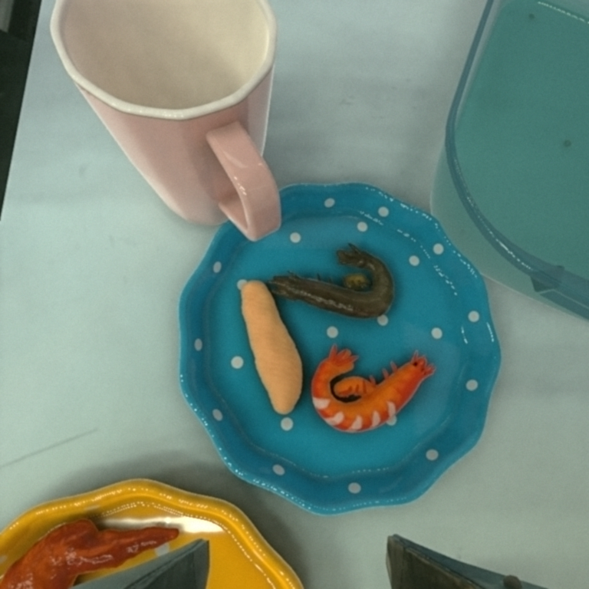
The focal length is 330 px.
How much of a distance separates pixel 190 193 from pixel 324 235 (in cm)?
9.2

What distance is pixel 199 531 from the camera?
0.580 feet

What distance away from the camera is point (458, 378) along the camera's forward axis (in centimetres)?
21.2

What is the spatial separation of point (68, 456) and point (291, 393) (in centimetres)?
13.1

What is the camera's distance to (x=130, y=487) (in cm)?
16.3

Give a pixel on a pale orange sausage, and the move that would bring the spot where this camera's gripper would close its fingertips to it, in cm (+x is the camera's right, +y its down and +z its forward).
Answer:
(282,362), offset (-0.7, -3.5, 8.7)

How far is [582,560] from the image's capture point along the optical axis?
0.204 meters

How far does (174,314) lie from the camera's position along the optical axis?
8.28 inches

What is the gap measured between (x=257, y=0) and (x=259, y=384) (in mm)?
187

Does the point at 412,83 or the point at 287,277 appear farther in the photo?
the point at 412,83

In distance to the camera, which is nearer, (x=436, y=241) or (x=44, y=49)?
(x=436, y=241)

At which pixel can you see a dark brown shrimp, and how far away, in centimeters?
(315,290), 20.2 centimeters

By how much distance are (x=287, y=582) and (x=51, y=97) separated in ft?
1.116

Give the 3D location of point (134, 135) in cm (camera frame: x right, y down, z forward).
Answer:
(-6.3, -6.3, 13.0)

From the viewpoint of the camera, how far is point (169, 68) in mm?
180

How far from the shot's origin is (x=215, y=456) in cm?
19.4

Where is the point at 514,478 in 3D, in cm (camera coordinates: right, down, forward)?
(14.2, 11.9, 21.1)

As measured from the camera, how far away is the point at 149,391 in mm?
198

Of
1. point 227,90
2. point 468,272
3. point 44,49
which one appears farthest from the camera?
point 44,49
